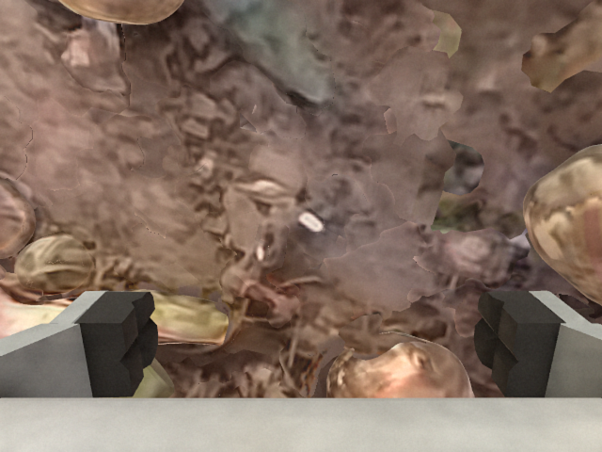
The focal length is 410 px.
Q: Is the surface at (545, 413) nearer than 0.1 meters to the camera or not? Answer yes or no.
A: Yes
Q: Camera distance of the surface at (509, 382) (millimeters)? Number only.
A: 86
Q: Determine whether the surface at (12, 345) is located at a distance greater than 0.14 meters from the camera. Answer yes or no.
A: No
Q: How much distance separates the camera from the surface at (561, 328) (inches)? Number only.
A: 3.2
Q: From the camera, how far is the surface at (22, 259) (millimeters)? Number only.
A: 165
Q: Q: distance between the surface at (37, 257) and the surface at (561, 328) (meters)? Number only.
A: 0.178
